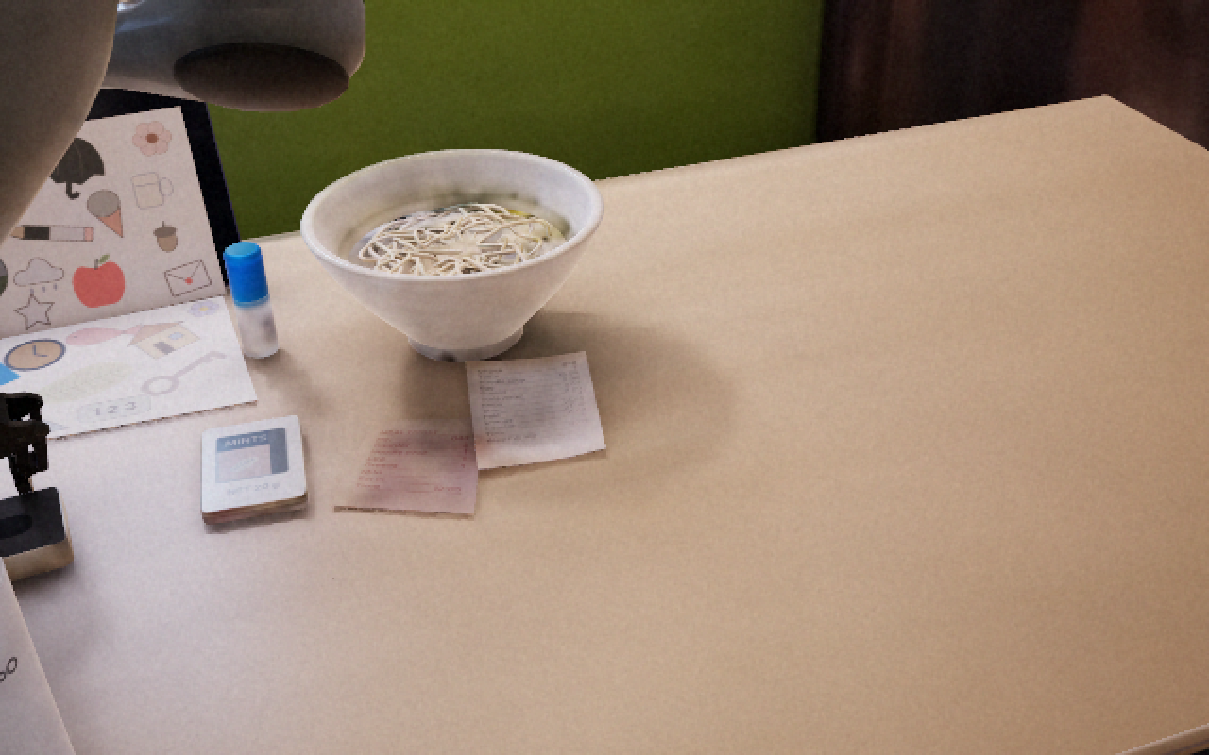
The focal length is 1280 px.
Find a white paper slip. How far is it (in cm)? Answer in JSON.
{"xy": [507, 431], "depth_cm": 82.2}
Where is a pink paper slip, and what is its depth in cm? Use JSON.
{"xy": [433, 453], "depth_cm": 80.6}
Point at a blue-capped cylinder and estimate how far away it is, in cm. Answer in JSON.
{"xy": [259, 331], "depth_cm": 89.8}
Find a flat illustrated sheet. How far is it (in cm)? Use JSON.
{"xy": [204, 353], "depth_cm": 91.4}
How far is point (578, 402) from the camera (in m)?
0.848
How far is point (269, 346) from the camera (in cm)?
90.8
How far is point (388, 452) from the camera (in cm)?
80.9
